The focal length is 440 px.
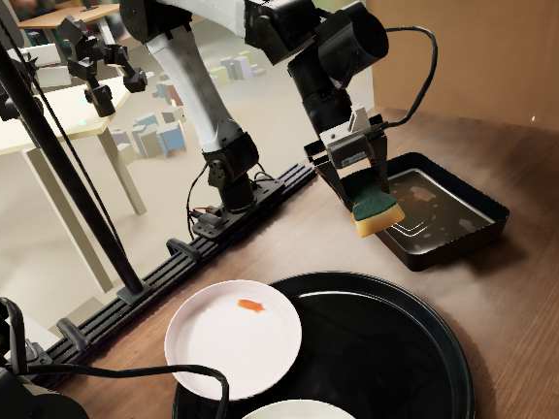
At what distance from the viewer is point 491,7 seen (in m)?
0.877

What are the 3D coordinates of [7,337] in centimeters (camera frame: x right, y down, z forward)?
(-17.5, 8.2, 28.6)

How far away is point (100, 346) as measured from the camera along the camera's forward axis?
67.4cm

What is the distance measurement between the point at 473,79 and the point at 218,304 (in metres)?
0.756

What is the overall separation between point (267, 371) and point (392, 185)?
0.450m

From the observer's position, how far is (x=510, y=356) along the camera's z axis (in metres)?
0.524

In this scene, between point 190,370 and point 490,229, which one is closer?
point 190,370

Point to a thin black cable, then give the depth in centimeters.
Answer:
[117,239], 70.6 centimeters

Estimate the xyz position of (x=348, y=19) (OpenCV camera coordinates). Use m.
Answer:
(0.074, -0.203, 0.467)

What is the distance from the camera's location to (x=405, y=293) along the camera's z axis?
60.7 cm

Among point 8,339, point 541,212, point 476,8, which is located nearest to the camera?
point 8,339

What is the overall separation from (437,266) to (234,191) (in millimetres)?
370

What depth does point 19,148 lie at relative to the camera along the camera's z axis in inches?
62.90

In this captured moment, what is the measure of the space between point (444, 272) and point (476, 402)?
210mm

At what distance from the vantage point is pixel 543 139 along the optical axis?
2.922ft

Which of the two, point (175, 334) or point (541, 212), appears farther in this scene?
point (541, 212)

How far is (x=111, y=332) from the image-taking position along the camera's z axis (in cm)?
68.1

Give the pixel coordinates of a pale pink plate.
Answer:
(226, 315)

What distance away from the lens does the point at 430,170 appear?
0.840 meters
